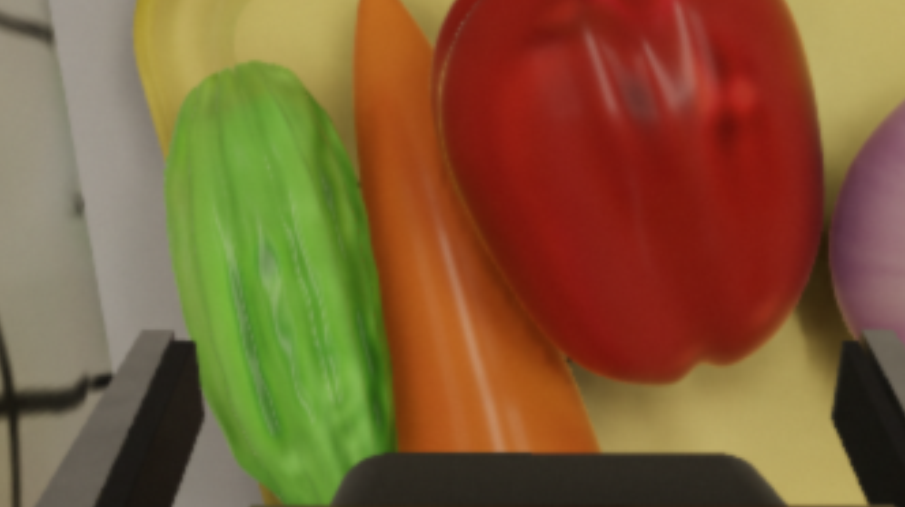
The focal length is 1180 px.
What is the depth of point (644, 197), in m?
0.22
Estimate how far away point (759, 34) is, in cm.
22.7
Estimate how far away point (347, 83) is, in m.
0.31
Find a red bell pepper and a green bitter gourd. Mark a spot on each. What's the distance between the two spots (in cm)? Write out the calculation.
Red bell pepper: pixel (611, 151), depth ≈ 22.0 cm
Green bitter gourd: pixel (263, 200), depth ≈ 26.2 cm
Offset across the image ≈ 7.4 cm
Depth offset = 26.2 − 22.0 = 4.2 cm
Total distance = √(offset across the image² + depth offset²) = √(7.4² + 4.2²) = 8.5 cm
